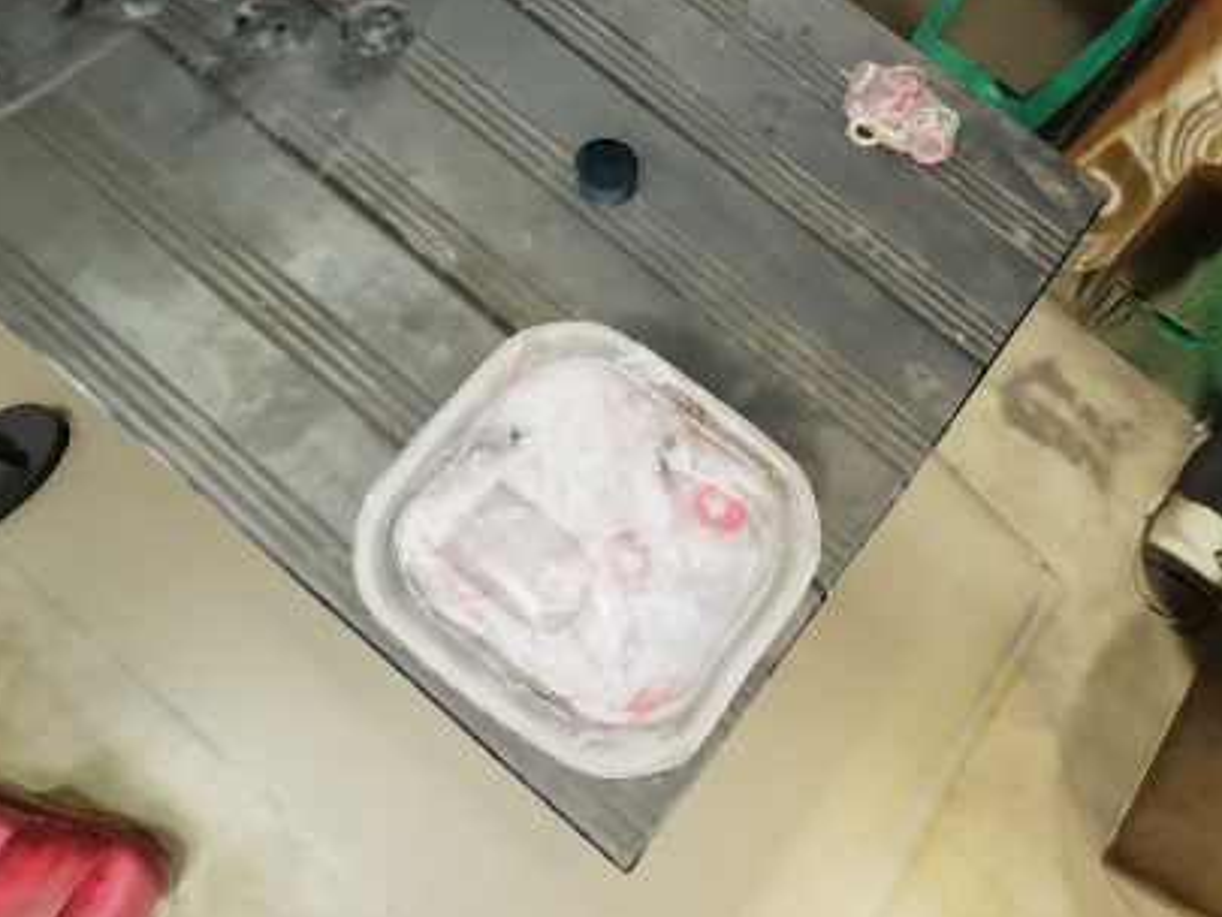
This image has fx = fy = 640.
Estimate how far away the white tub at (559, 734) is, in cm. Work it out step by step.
Actual size ≈ 15.0 cm
Edge pixels: (425, 427), (751, 666)
Apparent size = sqrt((751 - 425)^2 + (666 - 427)^2) = 404 px
Depth = focal length * actual size / apparent size = 640 * 15.0 / 404 = 23.8 cm
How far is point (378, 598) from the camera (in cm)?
22.3
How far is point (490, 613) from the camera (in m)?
0.237
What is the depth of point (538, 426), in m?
0.252
